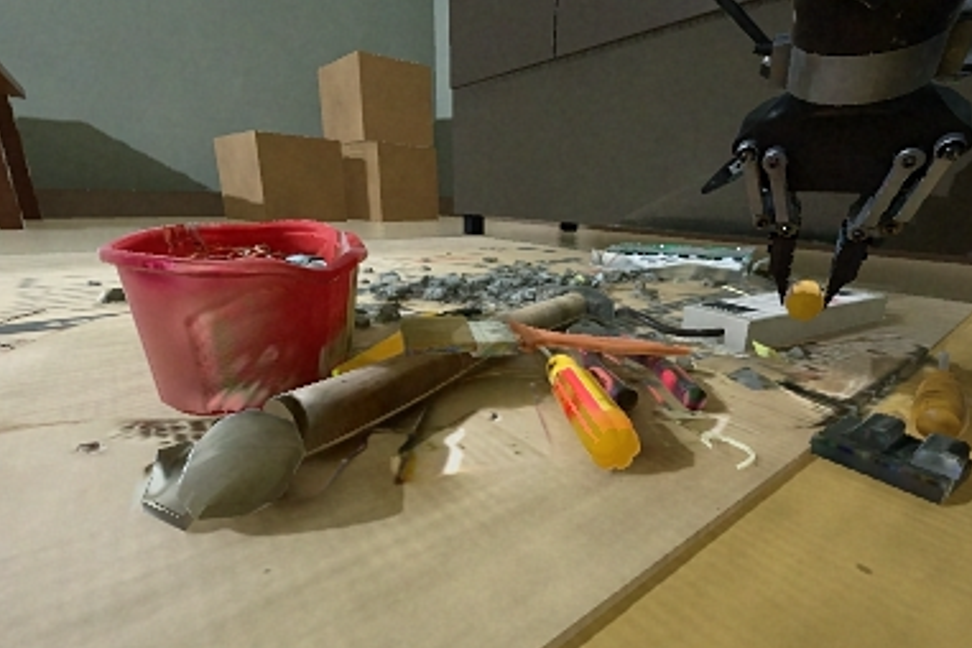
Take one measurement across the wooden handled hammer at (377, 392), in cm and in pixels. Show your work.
Physical size ≈ 2.7 cm
Edges: (368, 365), (385, 415)
Apparent size = sqrt((385 - 368)^2 + (415 - 365)^2) = 53 px
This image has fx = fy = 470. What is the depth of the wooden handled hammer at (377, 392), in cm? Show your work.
Distance from the camera = focal length * physical size / apparent size = 470 * 2.7 / 53 = 23.9 cm
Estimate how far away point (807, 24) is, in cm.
18.3
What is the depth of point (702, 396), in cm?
26.7
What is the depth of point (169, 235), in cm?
31.0
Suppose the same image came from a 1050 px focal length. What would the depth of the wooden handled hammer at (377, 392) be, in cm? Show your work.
Distance from the camera = focal length * physical size / apparent size = 1050 * 2.7 / 53 = 53.5 cm
